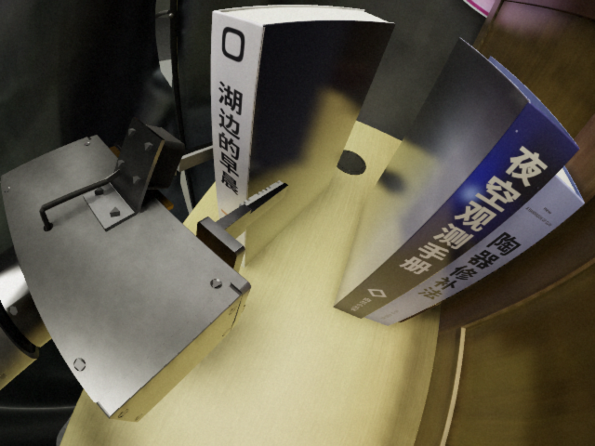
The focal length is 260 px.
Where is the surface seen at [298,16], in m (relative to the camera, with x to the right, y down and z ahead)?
(0.001, -0.112, 0.110)

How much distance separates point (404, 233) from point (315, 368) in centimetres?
17.1

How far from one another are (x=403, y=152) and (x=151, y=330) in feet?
0.854

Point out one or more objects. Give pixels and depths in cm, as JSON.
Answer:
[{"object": "dark book", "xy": [471, 111], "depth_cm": 11.5}, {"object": "light grey book", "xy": [453, 276], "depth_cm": 16.4}]

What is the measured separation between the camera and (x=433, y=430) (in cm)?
12.9

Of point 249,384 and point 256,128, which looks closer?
point 256,128

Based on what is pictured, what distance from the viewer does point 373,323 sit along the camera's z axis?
0.908 feet

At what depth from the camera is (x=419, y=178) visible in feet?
0.563

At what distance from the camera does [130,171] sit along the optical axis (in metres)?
0.098

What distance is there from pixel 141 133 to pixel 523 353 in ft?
0.766

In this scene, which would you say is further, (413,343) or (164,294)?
(413,343)

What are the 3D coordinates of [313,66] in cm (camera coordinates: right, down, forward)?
(1.0, -9.3, 13.4)

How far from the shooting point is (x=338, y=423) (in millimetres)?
208

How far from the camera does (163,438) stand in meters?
0.166

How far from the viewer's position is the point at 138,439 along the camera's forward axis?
0.518 feet

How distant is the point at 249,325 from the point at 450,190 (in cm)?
22.4

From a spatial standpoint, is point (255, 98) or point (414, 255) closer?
point (255, 98)

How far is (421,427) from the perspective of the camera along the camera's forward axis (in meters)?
0.142
